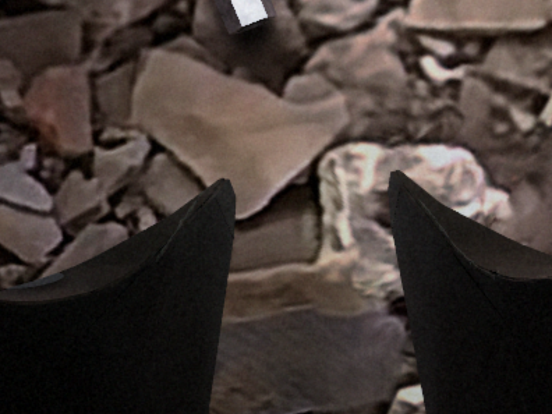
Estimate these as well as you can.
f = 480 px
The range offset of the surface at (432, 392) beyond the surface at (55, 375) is 4 centimeters.
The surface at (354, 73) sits 19 centimeters from the camera.
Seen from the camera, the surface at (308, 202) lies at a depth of 20 centimeters.
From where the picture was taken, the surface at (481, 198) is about 19 centimeters away.
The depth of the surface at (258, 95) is 19 centimeters.
